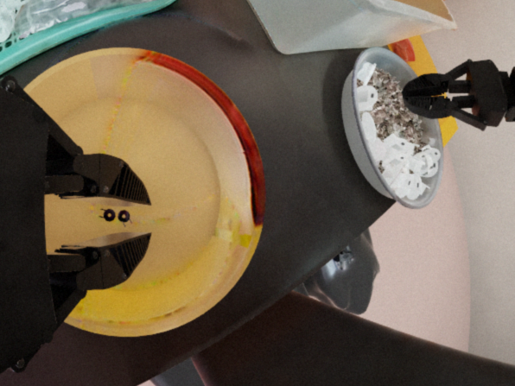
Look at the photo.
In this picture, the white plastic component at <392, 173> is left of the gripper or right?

right

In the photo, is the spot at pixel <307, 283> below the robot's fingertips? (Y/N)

Y

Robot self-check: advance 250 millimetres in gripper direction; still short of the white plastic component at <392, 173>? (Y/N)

N

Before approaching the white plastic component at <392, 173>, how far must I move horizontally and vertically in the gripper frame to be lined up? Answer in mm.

247 millimetres to the right, 51 millimetres up

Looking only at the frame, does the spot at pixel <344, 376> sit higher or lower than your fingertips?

lower

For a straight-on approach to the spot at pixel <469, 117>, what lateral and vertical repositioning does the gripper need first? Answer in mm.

367 millimetres to the right, 127 millimetres up

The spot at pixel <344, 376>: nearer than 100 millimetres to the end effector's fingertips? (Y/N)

N

